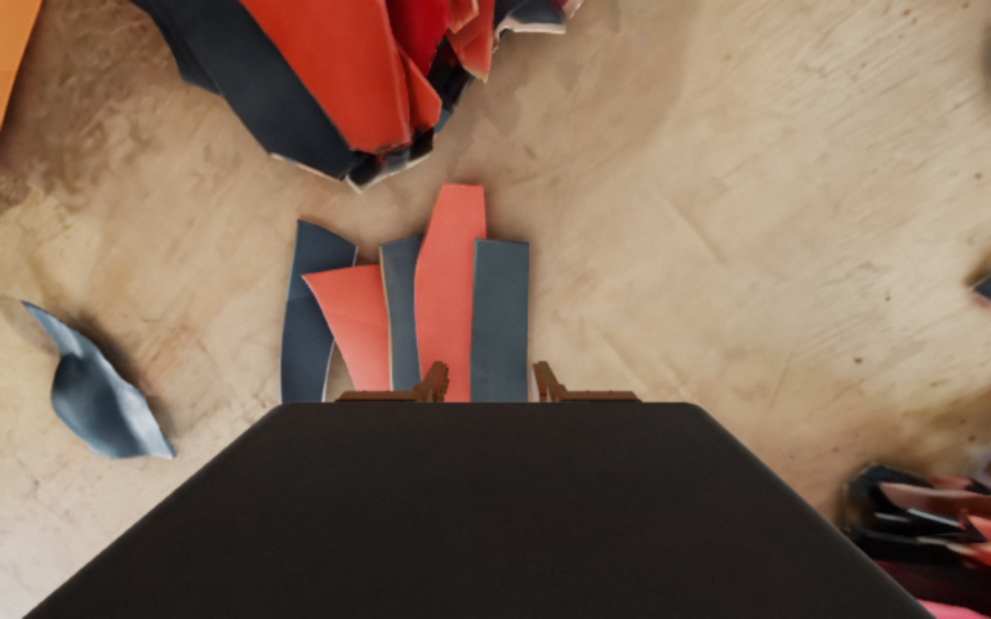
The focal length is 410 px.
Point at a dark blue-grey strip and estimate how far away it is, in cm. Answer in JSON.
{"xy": [489, 329], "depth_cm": 20.5}
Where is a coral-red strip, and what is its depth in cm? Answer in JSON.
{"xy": [443, 316], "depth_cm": 20.4}
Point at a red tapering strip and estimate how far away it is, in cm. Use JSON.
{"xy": [342, 292], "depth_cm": 19.8}
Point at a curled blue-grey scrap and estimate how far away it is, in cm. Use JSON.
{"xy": [88, 395], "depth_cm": 24.5}
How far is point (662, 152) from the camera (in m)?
0.18
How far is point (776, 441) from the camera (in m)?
0.21
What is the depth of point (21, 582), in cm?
30.4
